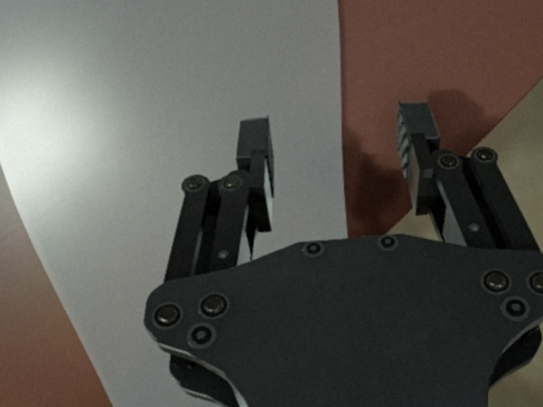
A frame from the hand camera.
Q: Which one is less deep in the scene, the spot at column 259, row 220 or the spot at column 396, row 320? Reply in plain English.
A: I'd say the spot at column 396, row 320.
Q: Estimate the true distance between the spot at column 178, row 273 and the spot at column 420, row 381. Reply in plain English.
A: Somewhere around 59 mm.
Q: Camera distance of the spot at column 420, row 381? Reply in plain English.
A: I'd estimate 106 mm.
